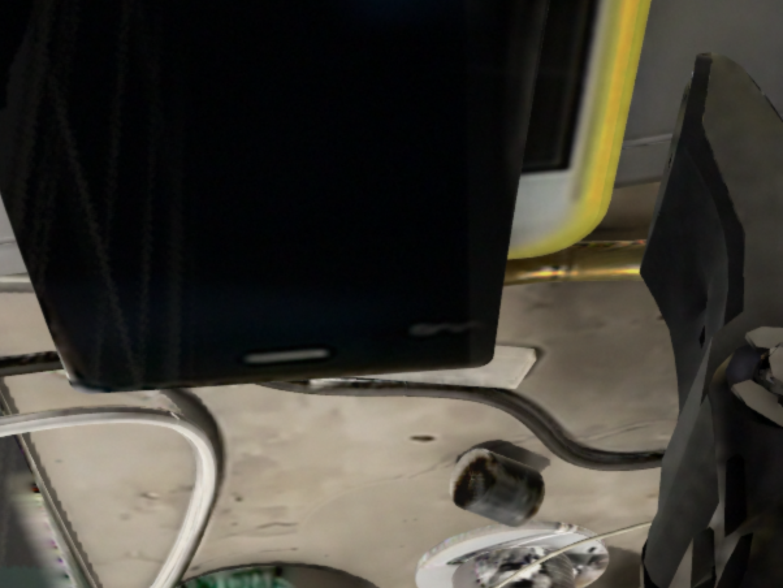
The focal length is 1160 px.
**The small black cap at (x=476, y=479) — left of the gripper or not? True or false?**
false

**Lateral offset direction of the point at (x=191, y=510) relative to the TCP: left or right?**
left

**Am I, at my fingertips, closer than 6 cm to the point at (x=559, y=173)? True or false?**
true

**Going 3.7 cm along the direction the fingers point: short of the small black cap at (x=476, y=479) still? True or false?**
false

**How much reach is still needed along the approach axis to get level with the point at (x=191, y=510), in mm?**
25 mm

